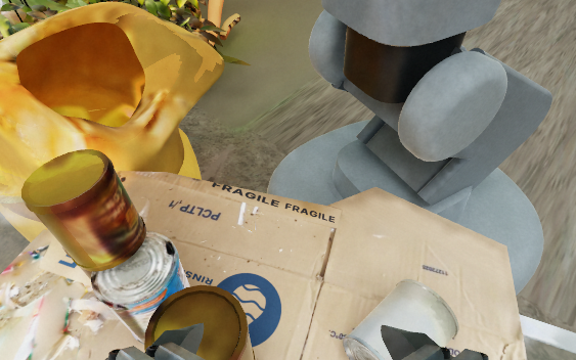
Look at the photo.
depth of the brown can located at (97,203) = 28.2 centimeters.
depth of the spot at pixel (401,171) = 67.9 centimeters.
depth of the spot at pixel (41,200) = 27.1 centimeters.
depth of the spot at pixel (169,170) = 75.3 centimeters.
